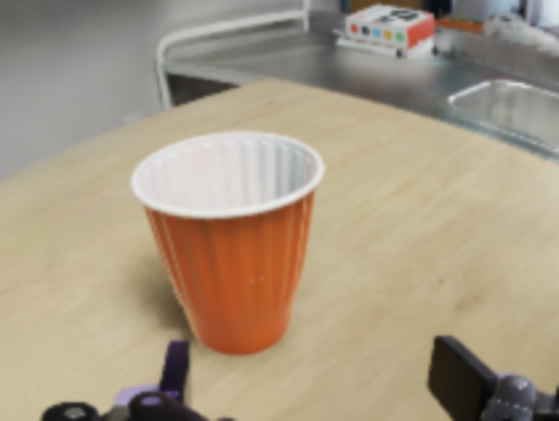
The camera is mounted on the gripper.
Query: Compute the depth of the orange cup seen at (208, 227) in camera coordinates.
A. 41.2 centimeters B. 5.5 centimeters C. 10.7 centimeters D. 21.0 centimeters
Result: D
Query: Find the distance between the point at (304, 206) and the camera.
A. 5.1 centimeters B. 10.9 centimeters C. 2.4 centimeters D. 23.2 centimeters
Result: D
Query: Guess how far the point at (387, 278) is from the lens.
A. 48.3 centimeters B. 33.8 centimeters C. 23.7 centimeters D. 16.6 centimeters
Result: B
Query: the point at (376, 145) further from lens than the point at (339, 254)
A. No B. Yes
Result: B
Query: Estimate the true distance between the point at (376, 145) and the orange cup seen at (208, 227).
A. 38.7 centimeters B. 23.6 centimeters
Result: A
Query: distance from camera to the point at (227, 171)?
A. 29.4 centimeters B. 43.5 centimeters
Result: A
